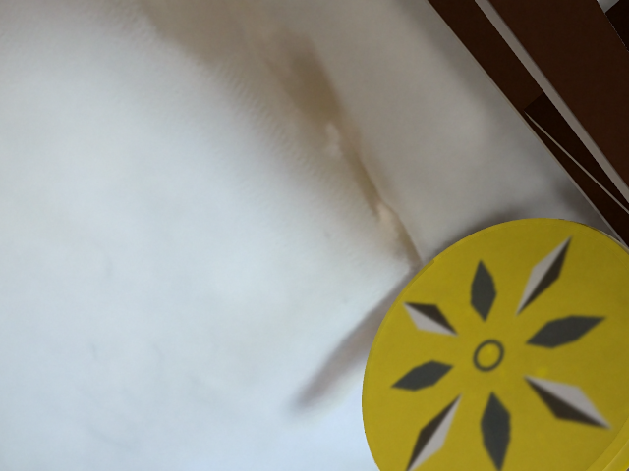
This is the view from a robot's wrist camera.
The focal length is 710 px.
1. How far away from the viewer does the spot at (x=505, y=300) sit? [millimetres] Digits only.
763
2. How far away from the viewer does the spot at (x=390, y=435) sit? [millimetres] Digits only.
771
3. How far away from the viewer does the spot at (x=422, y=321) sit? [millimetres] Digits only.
829
